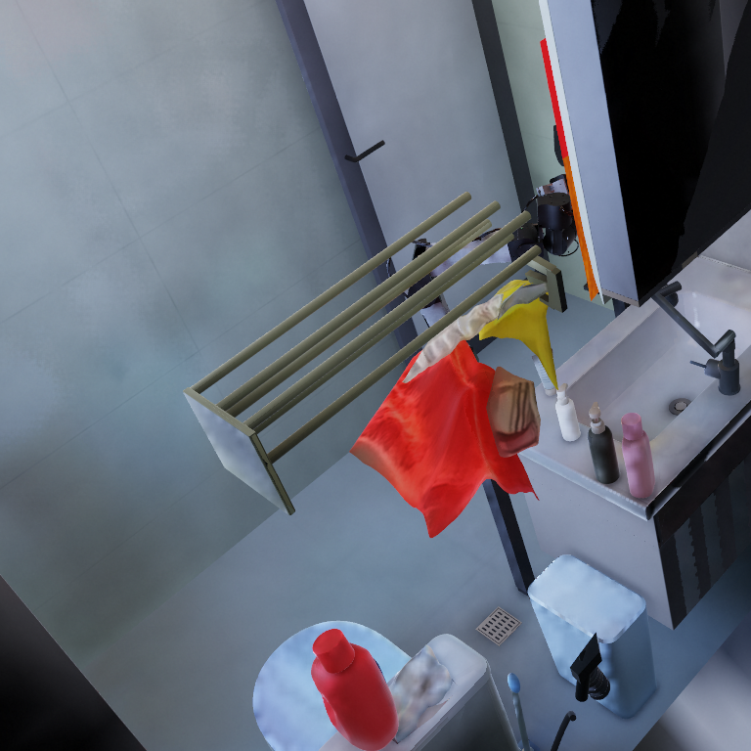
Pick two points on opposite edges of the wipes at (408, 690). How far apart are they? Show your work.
Real span ≈ 10.6 cm
Opposite edges: (395, 677), (433, 715)
Span in the image = √((433 − 395)² + (715 − 677)²) = 54 px
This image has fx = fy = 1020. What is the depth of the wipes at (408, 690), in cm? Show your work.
Distance from the camera = focal length × real span ÷ span in the image = 1020 × 10.6 ÷ 54 = 200.2 cm
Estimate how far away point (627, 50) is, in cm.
176.1
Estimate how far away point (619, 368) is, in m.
2.607
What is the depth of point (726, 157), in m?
1.926
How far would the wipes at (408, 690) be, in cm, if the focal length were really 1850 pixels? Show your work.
Distance from the camera = focal length × real span ÷ span in the image = 1850 × 10.6 ÷ 54 = 363.1 cm
